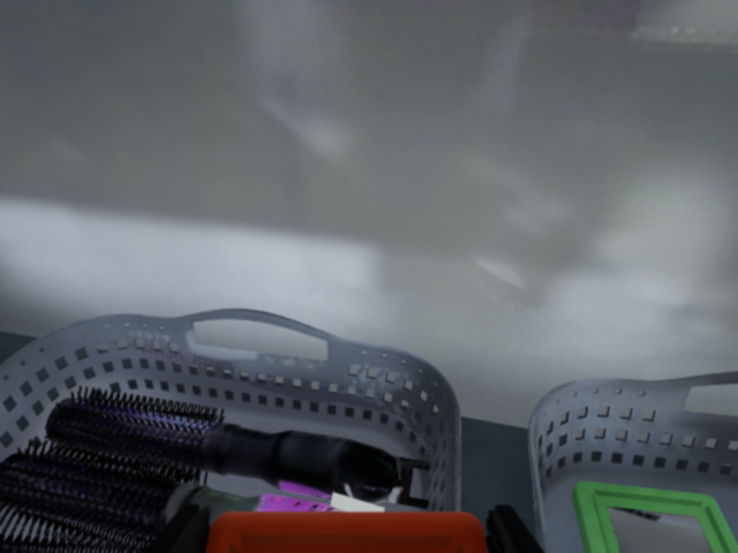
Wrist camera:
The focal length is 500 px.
What is the distance between the camera and the black hairbrush @ (8, 546)?
A: 225 centimetres
B: 48 centimetres
C: 22 centimetres
D: 104 centimetres
C
What distance is the spot at (294, 461) from the camera at?
A: 54 centimetres
B: 27 centimetres
C: 14 centimetres
B
Does the gap between the lens and the spot at (321, 538) exceed 7 centimetres?
A: Yes
B: No
A
Say whether the spot at (522, 545) sits closer to the lens than the spot at (389, 507) does.
A: Yes
B: No
A
What's nearer the camera in this picture, the spot at (299, 497) or the spot at (449, 525)?
A: the spot at (299, 497)
B: the spot at (449, 525)
B
How far is the spot at (630, 396) from where the picture was taken?
A: 27 centimetres
B: 13 centimetres
C: 6 centimetres
A
What's the 3D distance the black hairbrush @ (8, 546) to the spot at (321, 538)?
A: 10 centimetres
B: 6 centimetres
C: 18 centimetres
D: 33 centimetres
C
